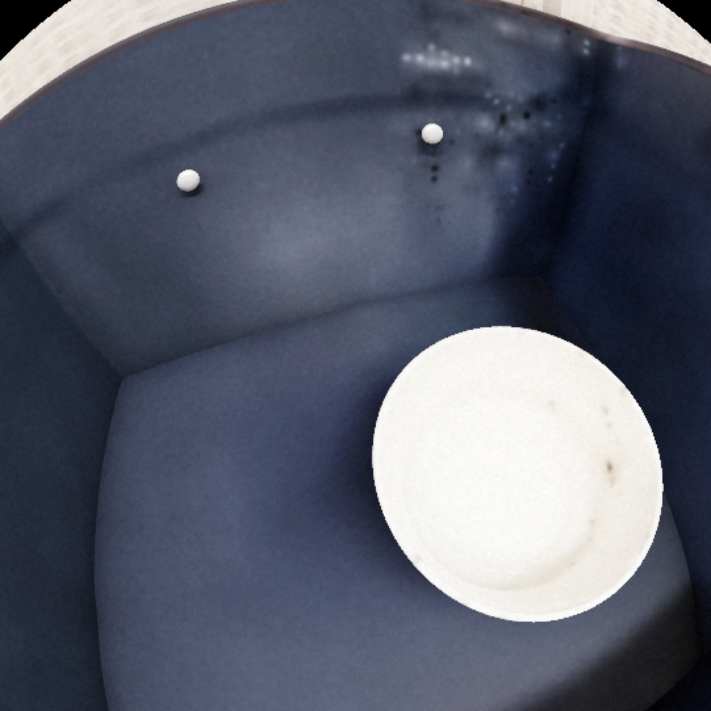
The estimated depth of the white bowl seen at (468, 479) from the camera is 5.5 in.
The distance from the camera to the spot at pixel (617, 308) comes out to 6.3 in.
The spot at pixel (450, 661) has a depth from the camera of 3.7 in.
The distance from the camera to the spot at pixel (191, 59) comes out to 3.8 in.
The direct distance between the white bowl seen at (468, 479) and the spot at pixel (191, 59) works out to 8.4 in.
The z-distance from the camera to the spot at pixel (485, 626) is 4.0 in.
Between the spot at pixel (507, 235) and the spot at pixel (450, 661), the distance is 9.3 in.
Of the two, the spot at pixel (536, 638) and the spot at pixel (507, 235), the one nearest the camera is the spot at pixel (536, 638).
